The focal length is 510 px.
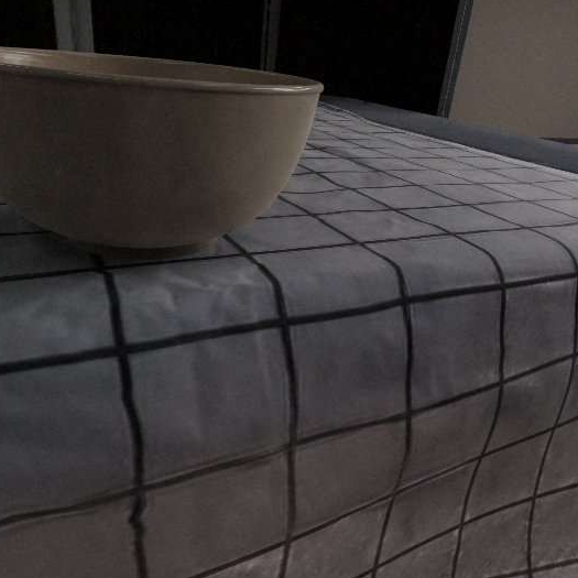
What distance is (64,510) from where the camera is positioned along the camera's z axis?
0.13 metres

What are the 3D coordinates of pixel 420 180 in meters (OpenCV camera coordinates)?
(0.081, -0.067, 0.314)

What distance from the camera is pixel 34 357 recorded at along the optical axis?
0.392 feet

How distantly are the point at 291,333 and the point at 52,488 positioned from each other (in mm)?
75

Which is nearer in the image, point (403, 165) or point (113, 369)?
point (113, 369)

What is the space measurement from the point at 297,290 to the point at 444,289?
0.06 meters

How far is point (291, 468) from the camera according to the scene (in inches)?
6.40

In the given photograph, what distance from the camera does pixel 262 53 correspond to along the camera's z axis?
108.4 centimetres

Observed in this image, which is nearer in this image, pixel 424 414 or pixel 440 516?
pixel 424 414

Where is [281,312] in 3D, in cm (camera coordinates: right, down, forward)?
(-0.2, 0.7, 15.1)

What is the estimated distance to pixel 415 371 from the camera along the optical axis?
0.18 metres

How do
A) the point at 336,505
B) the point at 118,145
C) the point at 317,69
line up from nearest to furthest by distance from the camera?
1. the point at 118,145
2. the point at 336,505
3. the point at 317,69

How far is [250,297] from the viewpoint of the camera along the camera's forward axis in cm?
14.9

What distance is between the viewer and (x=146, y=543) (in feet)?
0.47

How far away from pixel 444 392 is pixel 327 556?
0.07 m

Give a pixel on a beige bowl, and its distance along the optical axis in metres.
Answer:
(122, 120), 0.116 metres

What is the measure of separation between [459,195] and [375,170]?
63 millimetres

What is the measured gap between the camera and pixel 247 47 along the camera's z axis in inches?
40.97
